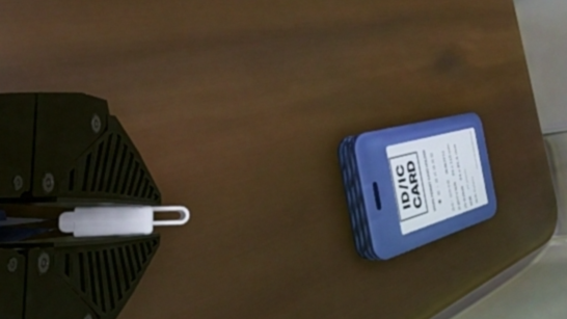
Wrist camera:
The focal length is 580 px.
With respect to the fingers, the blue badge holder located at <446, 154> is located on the right.
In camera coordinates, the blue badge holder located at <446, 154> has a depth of thirty-five centimetres.
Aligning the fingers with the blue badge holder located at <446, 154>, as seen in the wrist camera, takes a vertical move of four centimetres up.
